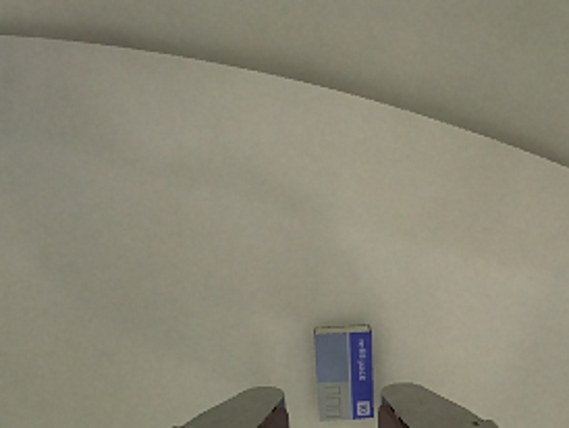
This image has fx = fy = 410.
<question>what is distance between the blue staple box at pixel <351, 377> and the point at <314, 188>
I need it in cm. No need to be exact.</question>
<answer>11 cm</answer>
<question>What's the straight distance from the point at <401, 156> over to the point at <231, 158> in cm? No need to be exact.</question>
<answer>10 cm</answer>
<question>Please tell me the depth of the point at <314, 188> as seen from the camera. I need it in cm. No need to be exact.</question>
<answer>23 cm</answer>
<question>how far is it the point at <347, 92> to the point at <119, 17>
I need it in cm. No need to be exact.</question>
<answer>14 cm</answer>
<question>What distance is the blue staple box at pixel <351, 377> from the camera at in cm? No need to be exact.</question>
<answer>21 cm</answer>
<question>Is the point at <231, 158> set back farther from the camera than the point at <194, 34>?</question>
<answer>Yep</answer>
